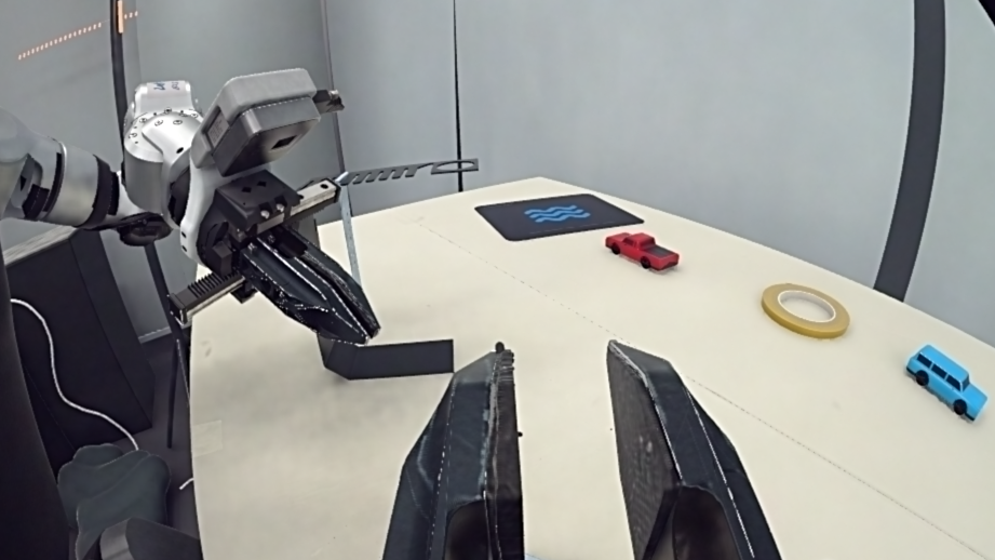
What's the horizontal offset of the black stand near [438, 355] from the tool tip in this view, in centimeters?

7.8 cm left

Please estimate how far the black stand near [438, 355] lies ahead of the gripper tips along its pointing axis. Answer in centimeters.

24.8 cm

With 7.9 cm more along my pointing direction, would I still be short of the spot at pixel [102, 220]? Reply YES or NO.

YES

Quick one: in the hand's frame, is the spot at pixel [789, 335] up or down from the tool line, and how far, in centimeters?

16.5 cm down

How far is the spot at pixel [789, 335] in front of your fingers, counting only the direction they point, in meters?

0.259 m

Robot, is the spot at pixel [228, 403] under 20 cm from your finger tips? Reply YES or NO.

NO

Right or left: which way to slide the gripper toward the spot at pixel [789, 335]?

right

